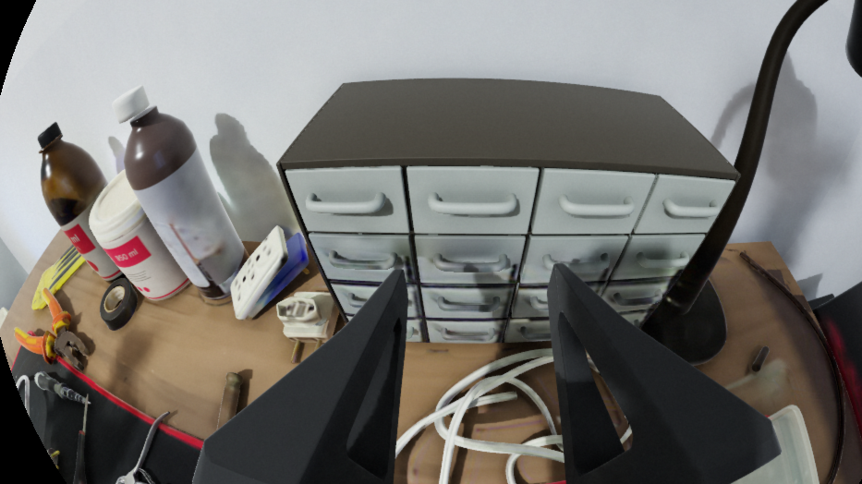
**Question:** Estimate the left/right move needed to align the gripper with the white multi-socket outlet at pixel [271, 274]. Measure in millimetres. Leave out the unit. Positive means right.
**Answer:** -153

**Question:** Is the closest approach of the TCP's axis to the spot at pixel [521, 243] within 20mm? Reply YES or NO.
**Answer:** NO

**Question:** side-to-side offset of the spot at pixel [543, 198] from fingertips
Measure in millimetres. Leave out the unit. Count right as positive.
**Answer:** +29

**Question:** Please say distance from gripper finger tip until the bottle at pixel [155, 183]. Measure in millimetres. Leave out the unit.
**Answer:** 229

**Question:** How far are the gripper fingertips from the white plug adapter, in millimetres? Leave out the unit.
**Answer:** 158

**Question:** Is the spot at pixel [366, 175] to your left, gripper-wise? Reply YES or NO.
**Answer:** YES

